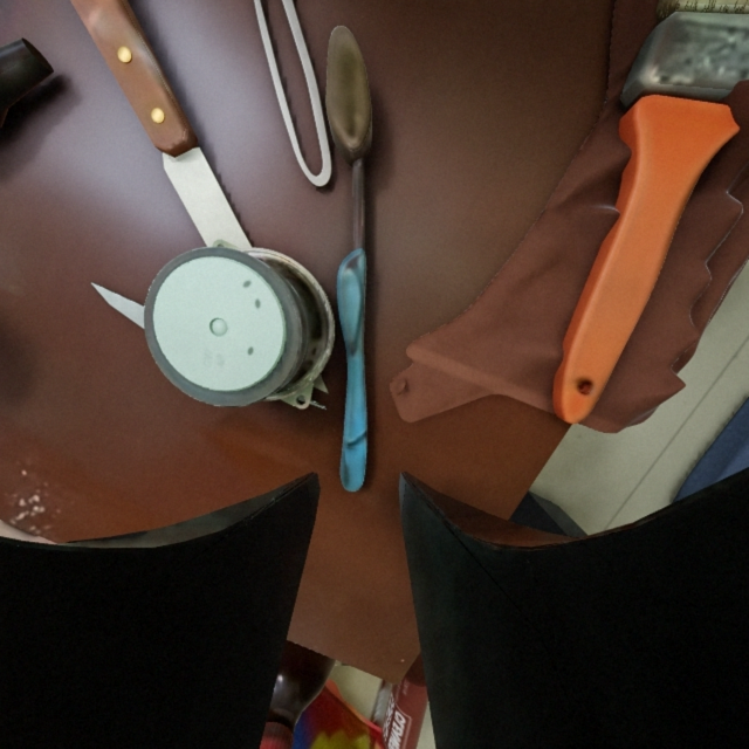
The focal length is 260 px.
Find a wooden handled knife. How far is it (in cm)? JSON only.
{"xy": [213, 215], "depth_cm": 12.7}
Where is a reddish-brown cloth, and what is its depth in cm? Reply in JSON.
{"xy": [507, 354], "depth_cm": 13.6}
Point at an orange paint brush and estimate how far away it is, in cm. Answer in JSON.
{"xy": [670, 110], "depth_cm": 10.8}
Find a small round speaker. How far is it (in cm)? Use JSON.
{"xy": [272, 310], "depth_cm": 9.9}
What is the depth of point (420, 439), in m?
0.151
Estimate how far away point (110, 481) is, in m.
0.158
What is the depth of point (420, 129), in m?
0.124
